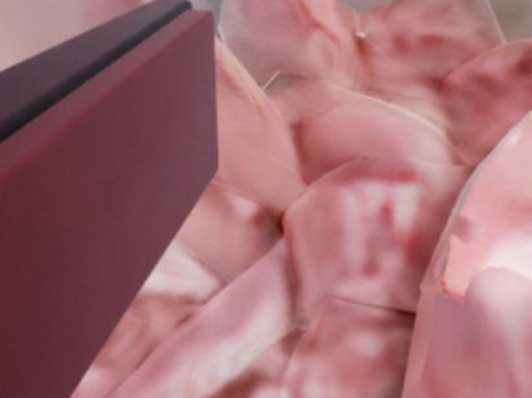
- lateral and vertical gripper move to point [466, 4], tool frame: right by 1.3 cm, then down by 1.9 cm
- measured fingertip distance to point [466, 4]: 19.4 cm
